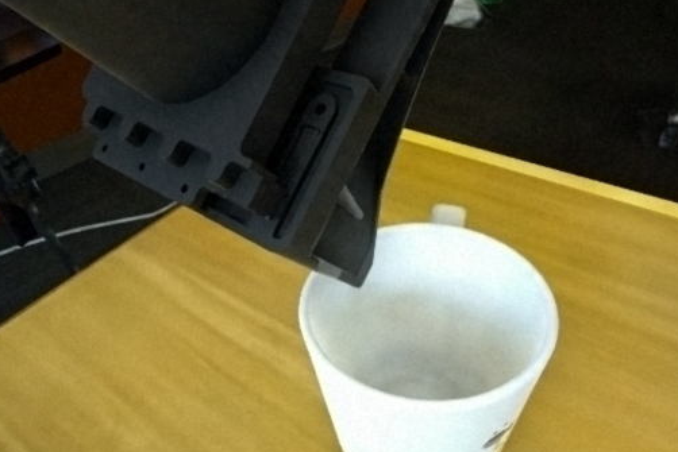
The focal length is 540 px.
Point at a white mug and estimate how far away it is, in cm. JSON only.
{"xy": [440, 293], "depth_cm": 25.5}
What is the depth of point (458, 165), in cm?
43.3
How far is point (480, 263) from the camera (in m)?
0.235
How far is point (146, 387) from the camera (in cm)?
29.4
